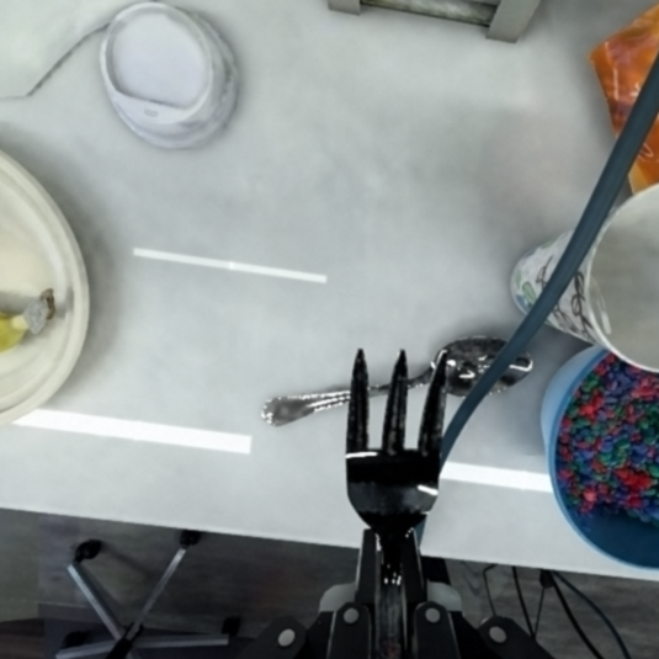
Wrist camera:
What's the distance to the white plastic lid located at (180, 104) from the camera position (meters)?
0.245m

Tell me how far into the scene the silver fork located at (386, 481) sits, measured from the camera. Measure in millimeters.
135mm

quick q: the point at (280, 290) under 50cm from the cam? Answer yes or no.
Yes

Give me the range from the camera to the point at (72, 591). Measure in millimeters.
1448mm

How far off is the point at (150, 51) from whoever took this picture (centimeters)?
24.1cm

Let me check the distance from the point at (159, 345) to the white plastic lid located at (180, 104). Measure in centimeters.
17.9cm

